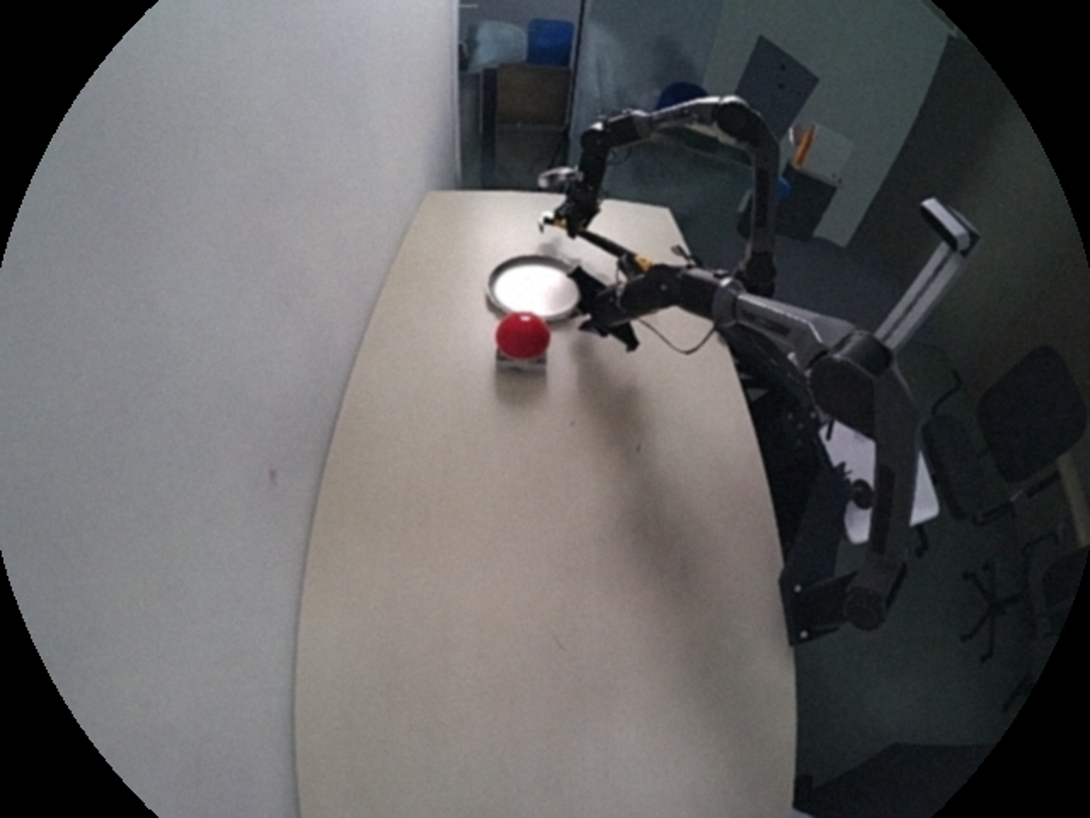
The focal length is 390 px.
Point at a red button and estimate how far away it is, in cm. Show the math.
Location: (530, 351)
Opposite edges: (520, 369), (525, 312)
Apparent span = √((525 − 520)² + (369 − 312)²) = 57 px
Physical span ≈ 9.2 cm
Depth = focal length × physical span ÷ apparent span = 390 × 9.2 ÷ 57 = 62.9 cm
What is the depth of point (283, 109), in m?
0.273
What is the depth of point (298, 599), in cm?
40.0
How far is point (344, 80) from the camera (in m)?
0.373
